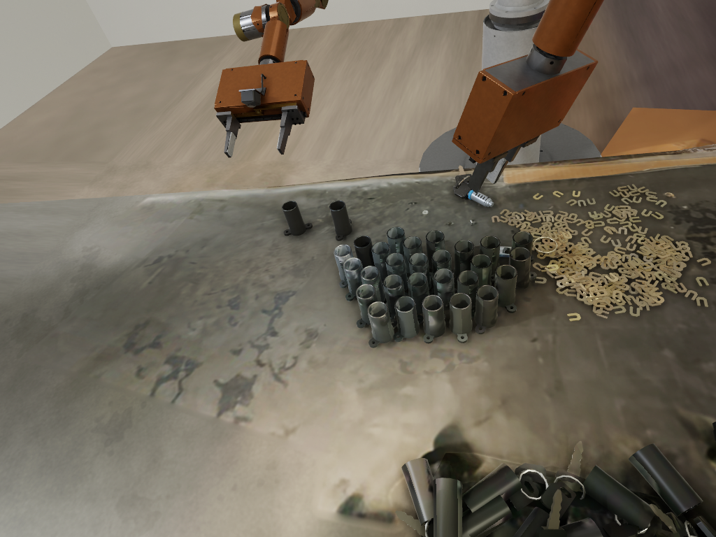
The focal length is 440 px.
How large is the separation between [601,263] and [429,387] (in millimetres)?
243

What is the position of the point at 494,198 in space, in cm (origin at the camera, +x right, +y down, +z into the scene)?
(18.5, -9.4, 60.2)

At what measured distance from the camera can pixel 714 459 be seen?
35.2cm

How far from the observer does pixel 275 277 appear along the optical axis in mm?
574

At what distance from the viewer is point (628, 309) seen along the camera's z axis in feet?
1.491

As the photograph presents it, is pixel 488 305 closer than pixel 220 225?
Yes

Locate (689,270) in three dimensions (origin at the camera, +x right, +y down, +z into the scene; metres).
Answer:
(0.353, 0.002, 0.473)

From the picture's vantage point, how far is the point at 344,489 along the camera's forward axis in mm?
385

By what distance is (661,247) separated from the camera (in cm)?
49.8

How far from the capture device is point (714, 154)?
586 millimetres

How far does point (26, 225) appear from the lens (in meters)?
0.765

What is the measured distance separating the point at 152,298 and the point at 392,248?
325mm

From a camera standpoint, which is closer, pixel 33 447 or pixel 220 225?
pixel 33 447

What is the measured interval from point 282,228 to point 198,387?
25.3cm

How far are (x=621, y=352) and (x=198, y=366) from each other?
43.9cm

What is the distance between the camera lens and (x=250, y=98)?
698mm

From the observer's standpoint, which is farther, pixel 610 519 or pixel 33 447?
pixel 33 447

